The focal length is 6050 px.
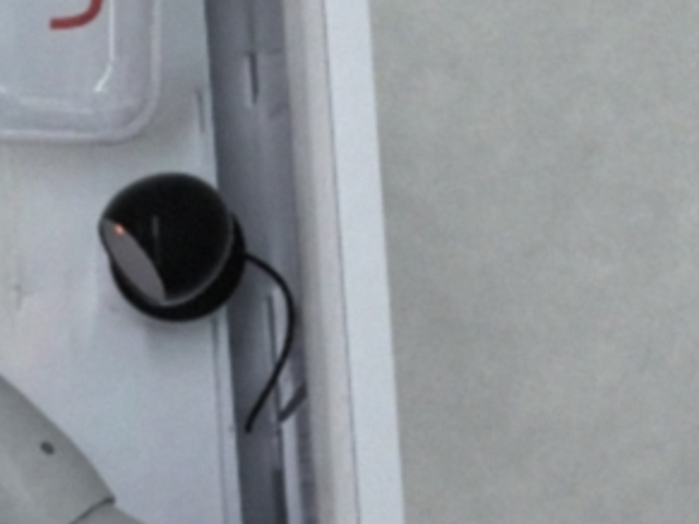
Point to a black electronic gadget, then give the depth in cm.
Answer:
[176, 236], 438.3 cm

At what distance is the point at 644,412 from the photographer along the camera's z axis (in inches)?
207.80

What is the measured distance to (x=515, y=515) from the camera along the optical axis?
5.261 m

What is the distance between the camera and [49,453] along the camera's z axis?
4.064 meters

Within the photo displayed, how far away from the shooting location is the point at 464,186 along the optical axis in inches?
208.85

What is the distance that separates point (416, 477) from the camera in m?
5.264

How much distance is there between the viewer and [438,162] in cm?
530.8

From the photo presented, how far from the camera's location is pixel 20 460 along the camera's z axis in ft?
13.270

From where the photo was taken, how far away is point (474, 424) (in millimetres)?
5272
